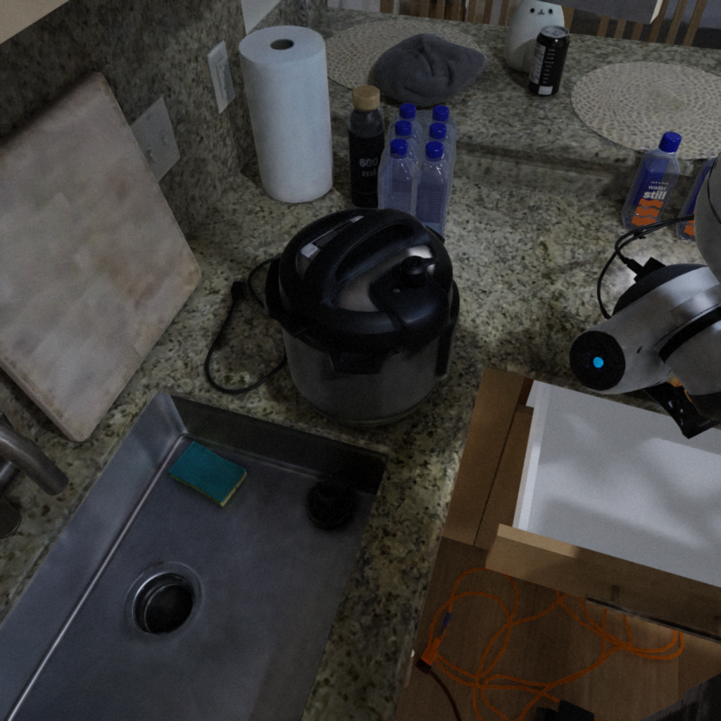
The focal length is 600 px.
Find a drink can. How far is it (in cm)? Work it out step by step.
Position in the image: (553, 60)
Opposite edges: (532, 57), (564, 63)
Apparent size = sqrt((564 - 532)^2 + (63 - 57)^2) = 33 px
True size ≈ 6.5 cm
Depth = focal length * true size / apparent size = 600 * 6.5 / 33 = 118.2 cm
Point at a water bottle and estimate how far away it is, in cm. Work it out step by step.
Position in the image: (647, 199)
Opposite edges: (632, 182), (669, 196)
Apparent size = sqrt((669 - 632)^2 + (196 - 182)^2) = 40 px
True size ≈ 7.4 cm
Depth = focal length * true size / apparent size = 600 * 7.4 / 40 = 111.0 cm
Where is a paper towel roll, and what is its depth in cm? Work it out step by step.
Position in the image: (289, 55)
Opposite edges: (250, 120), (329, 107)
Apparent size = sqrt((329 - 250)^2 + (120 - 107)^2) = 80 px
True size ≈ 15.1 cm
Depth = focal length * true size / apparent size = 600 * 15.1 / 80 = 113.2 cm
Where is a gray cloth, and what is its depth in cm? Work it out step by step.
Position in the image: (447, 72)
Opposite edges: (381, 54), (466, 86)
Apparent size = sqrt((466 - 381)^2 + (86 - 54)^2) = 91 px
True size ≈ 19.5 cm
Depth = focal length * true size / apparent size = 600 * 19.5 / 91 = 128.6 cm
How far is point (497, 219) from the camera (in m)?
1.20
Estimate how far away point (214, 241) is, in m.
1.17
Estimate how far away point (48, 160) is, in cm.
77.0
